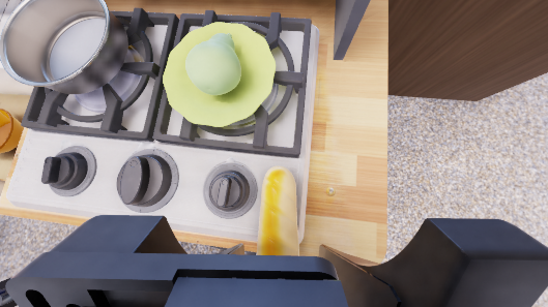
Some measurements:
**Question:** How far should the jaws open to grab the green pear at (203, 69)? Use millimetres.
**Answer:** 38 millimetres.

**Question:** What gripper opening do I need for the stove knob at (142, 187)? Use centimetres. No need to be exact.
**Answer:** 5 centimetres.

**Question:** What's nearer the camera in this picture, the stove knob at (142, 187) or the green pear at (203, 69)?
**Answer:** The green pear.

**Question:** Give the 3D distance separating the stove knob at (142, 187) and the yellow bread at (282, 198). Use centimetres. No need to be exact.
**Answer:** 12 centimetres.

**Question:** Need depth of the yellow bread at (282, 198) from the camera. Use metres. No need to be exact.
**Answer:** 0.15 metres.

